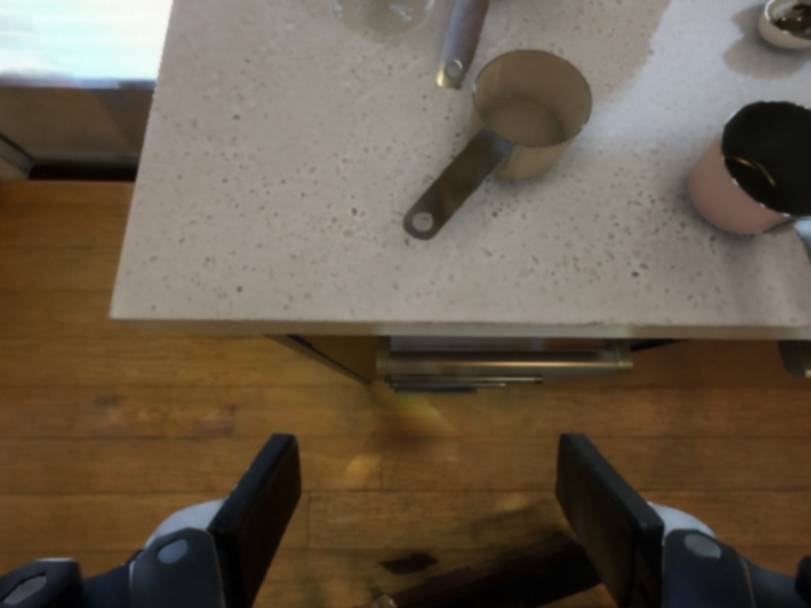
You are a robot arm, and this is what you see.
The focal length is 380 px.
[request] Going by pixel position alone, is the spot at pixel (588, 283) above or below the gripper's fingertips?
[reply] above
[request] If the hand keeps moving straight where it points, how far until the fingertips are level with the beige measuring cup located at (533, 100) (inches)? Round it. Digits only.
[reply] 5
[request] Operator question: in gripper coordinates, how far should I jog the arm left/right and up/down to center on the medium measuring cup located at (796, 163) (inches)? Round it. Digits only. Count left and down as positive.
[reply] (-7, -4)
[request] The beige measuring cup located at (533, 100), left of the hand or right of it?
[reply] right
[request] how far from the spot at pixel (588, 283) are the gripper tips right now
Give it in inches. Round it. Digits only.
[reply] 5
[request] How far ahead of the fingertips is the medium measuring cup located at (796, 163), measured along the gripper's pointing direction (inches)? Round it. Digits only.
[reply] 4
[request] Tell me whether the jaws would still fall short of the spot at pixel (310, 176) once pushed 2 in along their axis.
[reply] yes
